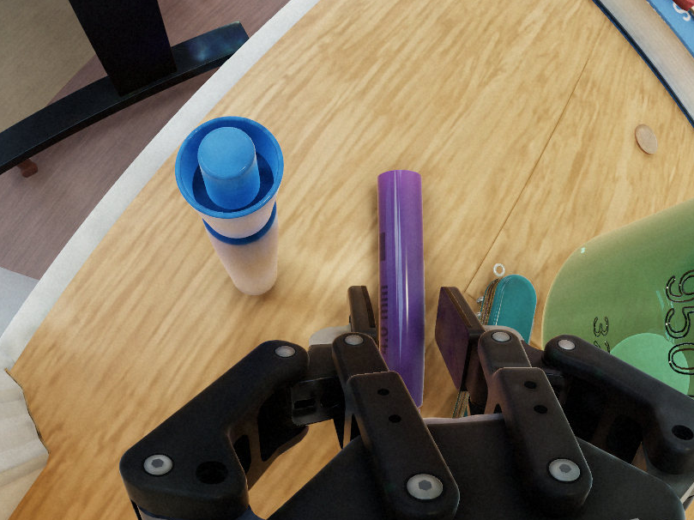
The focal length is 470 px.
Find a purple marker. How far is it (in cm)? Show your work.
Location: (401, 345)
Edges: (379, 289), (424, 288)
Size in pixels = √((424 - 379)² + (289 - 288)²) = 45 px
Physical size ≈ 1.7 cm
Depth = focal length · physical size / size in pixels = 470 · 1.7 / 45 = 17.8 cm
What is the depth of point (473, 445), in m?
0.085
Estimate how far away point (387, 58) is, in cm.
21.6
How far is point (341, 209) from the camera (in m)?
0.195
